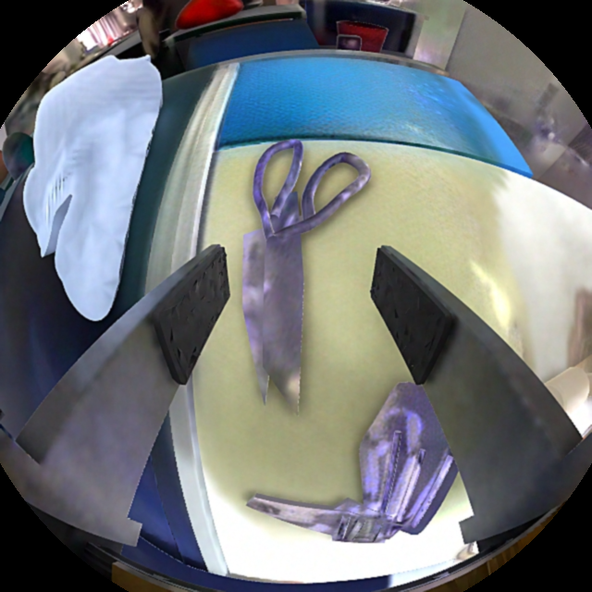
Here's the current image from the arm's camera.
> How far is it from the point at 103,116 over to the pale fabric at pixel 94,175? I need it in inches. No need to be exact. Spell it out.
Five inches
> What distance separates the point at 346,499 from the purple scissors at pixel 269,314? I need it in inches. No need to be exact. Spell it out.
Five inches
> The purple scissors at pixel 269,314: more than 8 inches from the lens or not? True or false?
False
